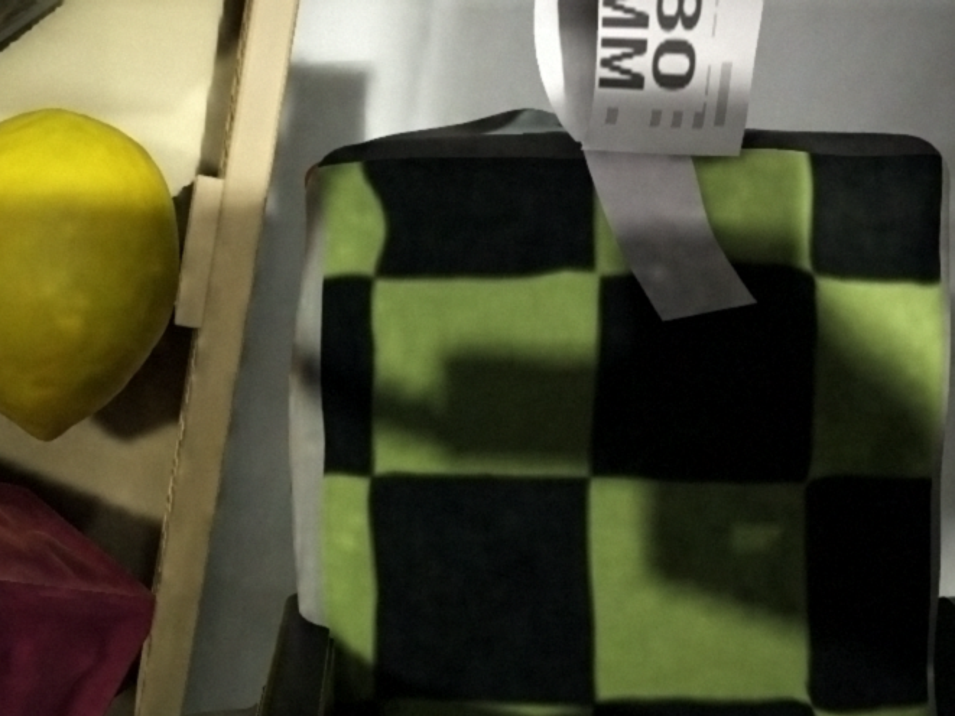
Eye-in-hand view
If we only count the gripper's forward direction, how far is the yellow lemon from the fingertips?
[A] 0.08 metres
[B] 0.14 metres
A
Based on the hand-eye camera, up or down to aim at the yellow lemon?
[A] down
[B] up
B
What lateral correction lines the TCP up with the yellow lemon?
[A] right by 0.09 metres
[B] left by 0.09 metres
B
